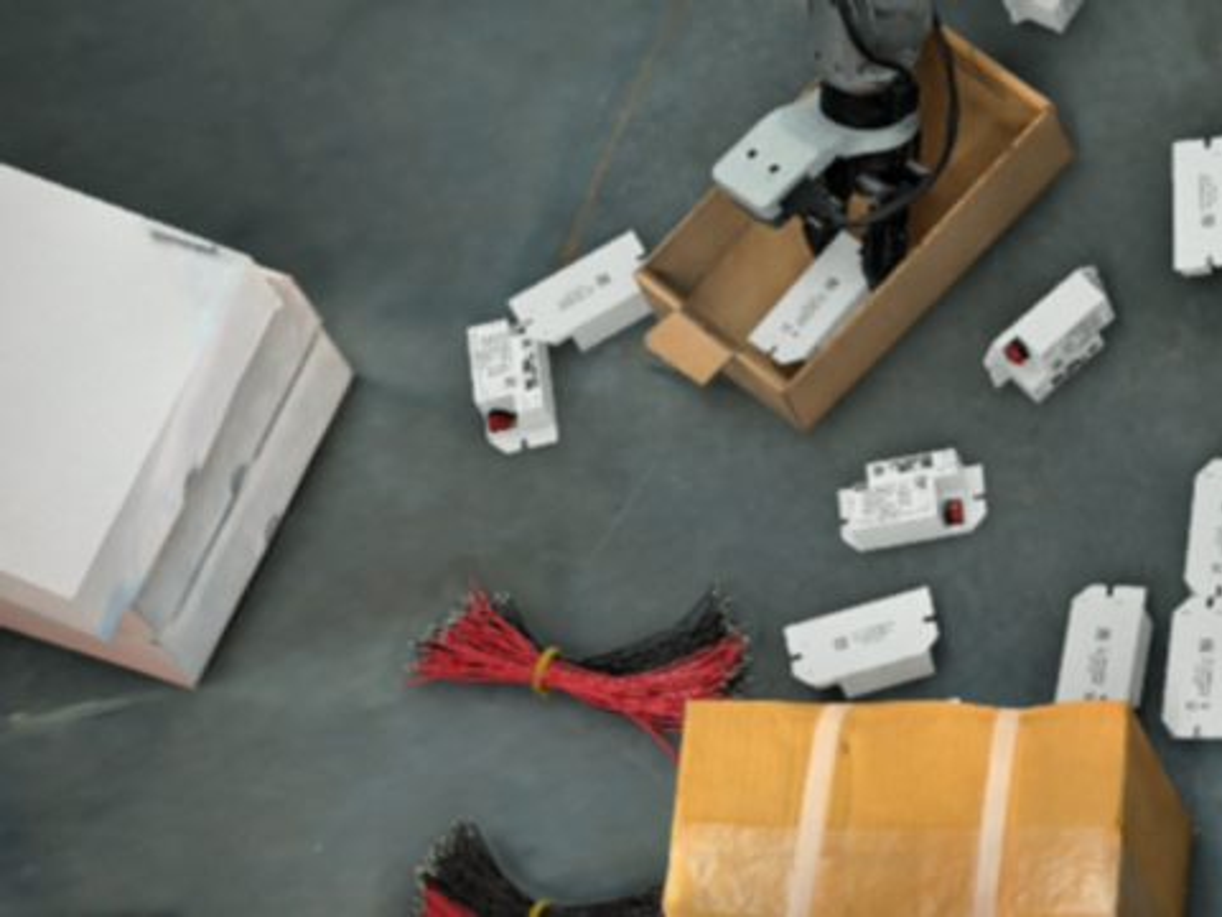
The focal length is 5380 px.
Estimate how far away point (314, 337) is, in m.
3.10
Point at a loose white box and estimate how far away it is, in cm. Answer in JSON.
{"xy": [1215, 202], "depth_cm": 302.4}
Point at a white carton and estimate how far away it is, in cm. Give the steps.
Position in the image: (296, 327)
Opposite edges: (154, 639), (294, 280)
Span in pixels = √((294 − 154)² + (639 − 280)²) = 385 px
Physical span ≈ 22.0 cm
Distance = focal length × physical span ÷ span in pixels = 5380 × 22.0 ÷ 385 = 307.4 cm
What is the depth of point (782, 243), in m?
3.11
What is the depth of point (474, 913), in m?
2.95
